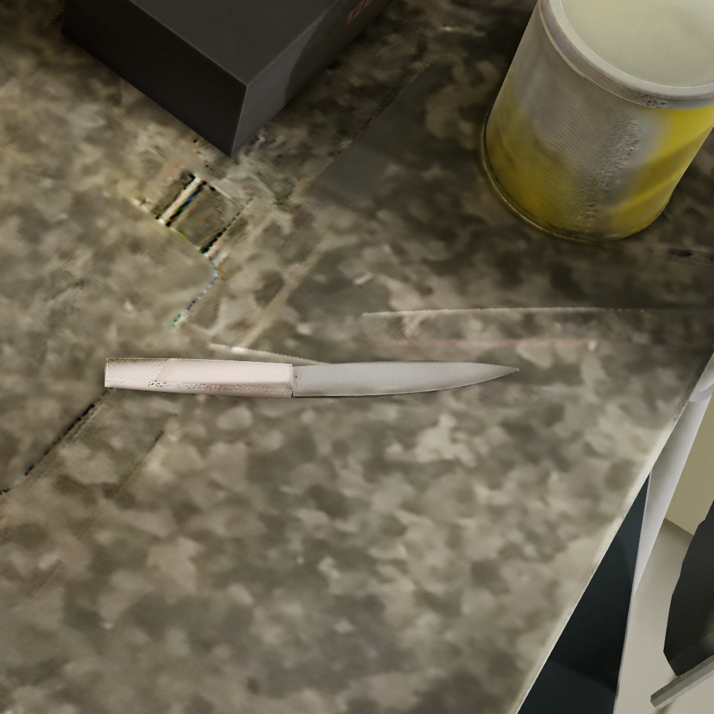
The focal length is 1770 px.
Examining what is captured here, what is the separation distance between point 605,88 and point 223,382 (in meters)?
0.200

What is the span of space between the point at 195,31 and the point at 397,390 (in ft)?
0.588

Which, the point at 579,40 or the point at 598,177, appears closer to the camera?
the point at 579,40

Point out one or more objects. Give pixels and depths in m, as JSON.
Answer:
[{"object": "knife", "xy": [253, 376], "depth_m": 0.748}]

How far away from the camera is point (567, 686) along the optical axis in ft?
3.442

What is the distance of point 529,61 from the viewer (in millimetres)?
774

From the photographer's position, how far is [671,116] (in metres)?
0.746

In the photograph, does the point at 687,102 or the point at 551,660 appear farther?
the point at 551,660

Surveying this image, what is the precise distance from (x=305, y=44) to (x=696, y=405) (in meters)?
0.492

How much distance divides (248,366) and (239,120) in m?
0.115

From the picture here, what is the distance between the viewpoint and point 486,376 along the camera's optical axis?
779mm

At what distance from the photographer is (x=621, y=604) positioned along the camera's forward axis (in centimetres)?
108.5

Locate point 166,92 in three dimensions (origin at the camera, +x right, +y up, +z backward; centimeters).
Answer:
(-8.6, 12.0, -80.5)

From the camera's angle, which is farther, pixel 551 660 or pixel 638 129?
pixel 551 660

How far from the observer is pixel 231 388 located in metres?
0.745

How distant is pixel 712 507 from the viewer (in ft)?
3.408

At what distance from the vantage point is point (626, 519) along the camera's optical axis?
1111 mm

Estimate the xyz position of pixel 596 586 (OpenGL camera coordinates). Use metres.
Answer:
(0.146, -0.140, -1.085)
